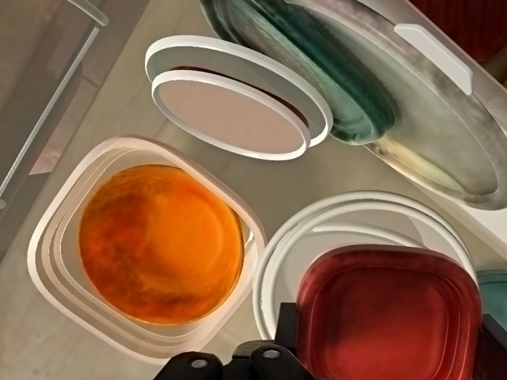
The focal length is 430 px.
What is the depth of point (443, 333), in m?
0.16
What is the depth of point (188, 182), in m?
0.22
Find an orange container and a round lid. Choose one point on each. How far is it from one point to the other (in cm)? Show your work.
Orange container: at (124, 235), depth ≈ 23.0 cm
Round lid: at (275, 133), depth ≈ 19.7 cm
Gap across the image ≈ 9.4 cm
Depth gap = 23.0 − 19.7 = 3.3 cm
Distance = √(gap across the image² + depth gap²) = √(9.4² + 3.3²) = 10.0 cm
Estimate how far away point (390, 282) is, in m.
0.15
